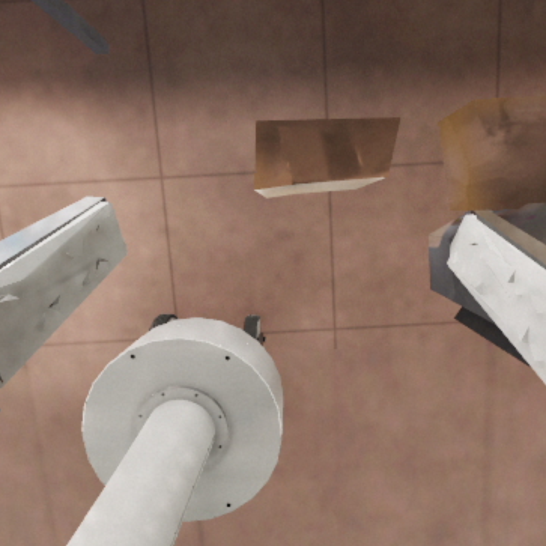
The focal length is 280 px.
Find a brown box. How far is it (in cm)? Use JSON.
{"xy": [351, 154], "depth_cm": 67.3}
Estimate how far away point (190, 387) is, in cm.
74.1
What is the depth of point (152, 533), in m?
0.465
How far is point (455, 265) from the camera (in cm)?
7.2
